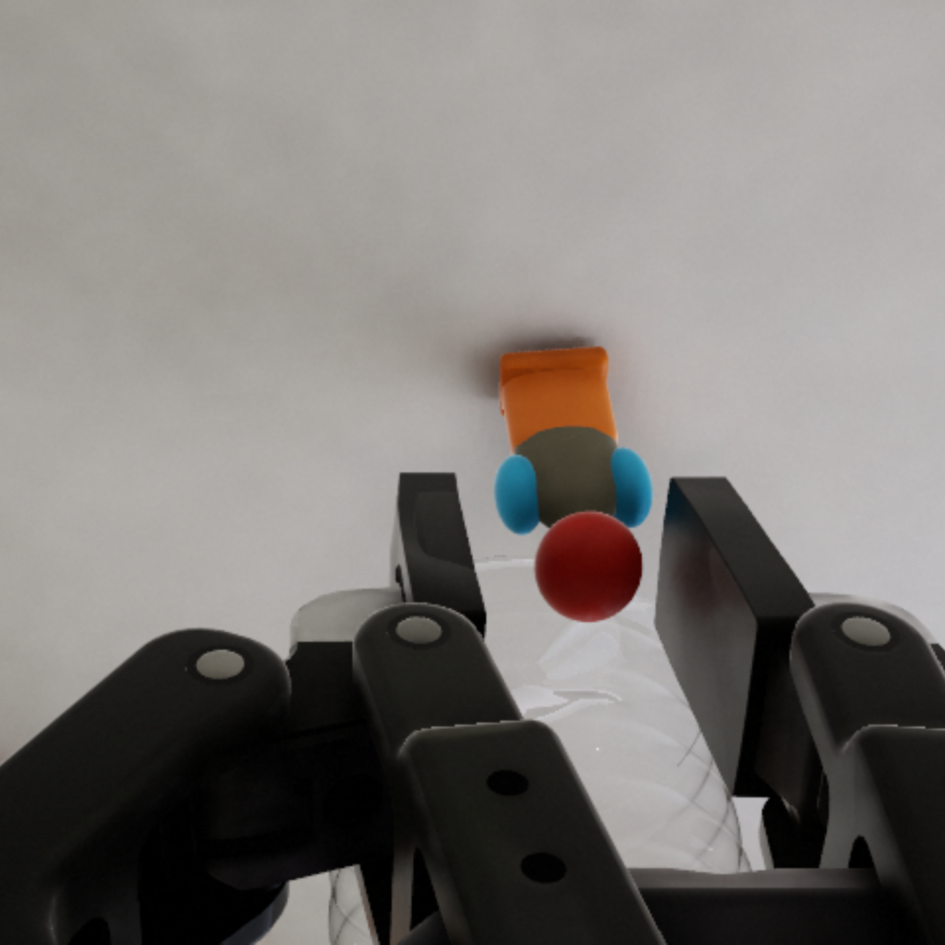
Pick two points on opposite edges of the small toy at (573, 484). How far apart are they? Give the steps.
True size ≈ 2.0 cm
Opposite edges: (494, 484), (651, 484)
Apparent size = 651 − 494 = 157 px
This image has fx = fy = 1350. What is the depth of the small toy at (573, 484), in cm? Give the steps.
Distance from the camera = focal length × true size / apparent size = 1350 × 2.0 / 157 = 17.2 cm
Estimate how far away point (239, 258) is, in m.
0.179
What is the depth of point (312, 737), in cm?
11.6
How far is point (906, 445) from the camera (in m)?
0.204
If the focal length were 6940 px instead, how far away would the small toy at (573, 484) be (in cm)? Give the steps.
Distance from the camera = focal length × true size / apparent size = 6940 × 2.0 / 157 = 88.4 cm
